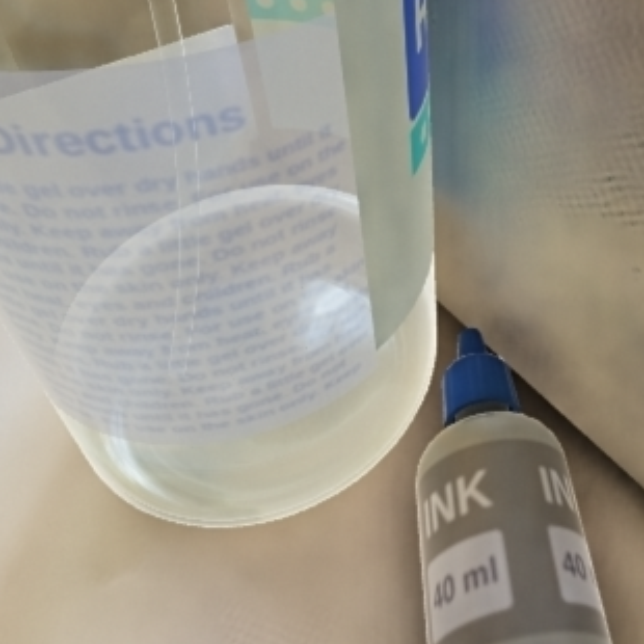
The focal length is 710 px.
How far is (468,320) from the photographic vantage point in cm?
21.9

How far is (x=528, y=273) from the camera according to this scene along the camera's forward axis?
0.572ft

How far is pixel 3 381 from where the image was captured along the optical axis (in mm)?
244

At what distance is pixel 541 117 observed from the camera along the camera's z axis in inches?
5.36

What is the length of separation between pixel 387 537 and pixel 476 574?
1.81 inches

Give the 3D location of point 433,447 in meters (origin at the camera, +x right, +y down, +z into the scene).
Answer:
(0.027, 0.028, 0.175)

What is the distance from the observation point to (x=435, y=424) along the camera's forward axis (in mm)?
210

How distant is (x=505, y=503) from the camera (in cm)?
15.6

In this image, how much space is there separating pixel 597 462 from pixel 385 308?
82 mm

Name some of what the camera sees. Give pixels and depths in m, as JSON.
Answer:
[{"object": "clear plastic bottle", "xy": [84, 69], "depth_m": 0.095}, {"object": "small bottle", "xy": [526, 640], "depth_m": 0.141}]

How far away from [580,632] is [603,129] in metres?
0.093

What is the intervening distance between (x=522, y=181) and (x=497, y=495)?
67 millimetres

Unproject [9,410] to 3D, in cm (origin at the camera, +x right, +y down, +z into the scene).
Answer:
(-8.1, 2.0, 23.8)

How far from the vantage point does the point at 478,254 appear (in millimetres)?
191

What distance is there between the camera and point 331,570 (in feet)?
0.635
